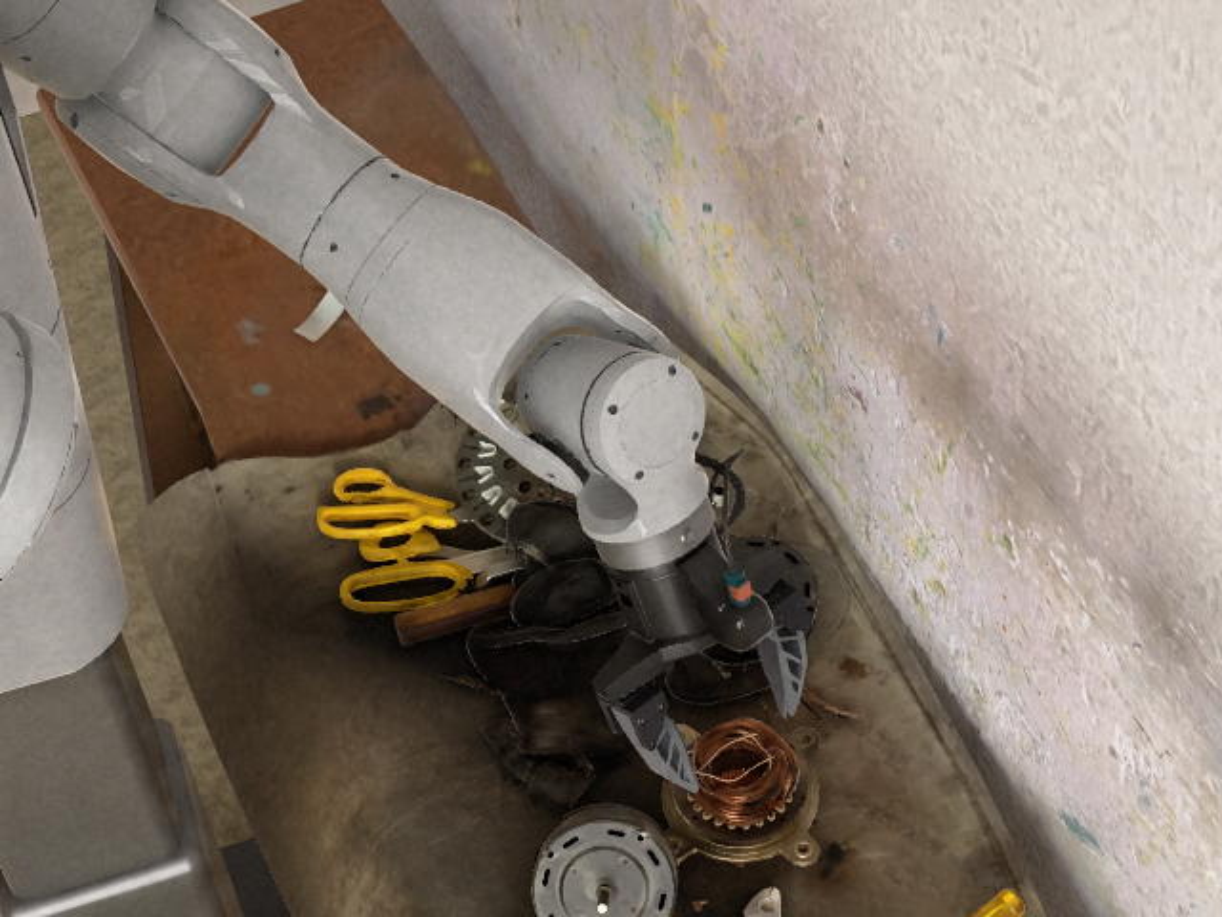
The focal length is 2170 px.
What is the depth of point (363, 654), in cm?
156.1
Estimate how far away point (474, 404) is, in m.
1.240
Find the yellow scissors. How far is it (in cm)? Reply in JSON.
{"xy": [421, 545], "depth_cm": 161.0}
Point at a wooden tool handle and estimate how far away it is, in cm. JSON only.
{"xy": [438, 616], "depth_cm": 155.9}
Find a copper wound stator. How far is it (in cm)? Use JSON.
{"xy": [778, 789], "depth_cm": 140.4}
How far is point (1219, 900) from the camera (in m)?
1.272
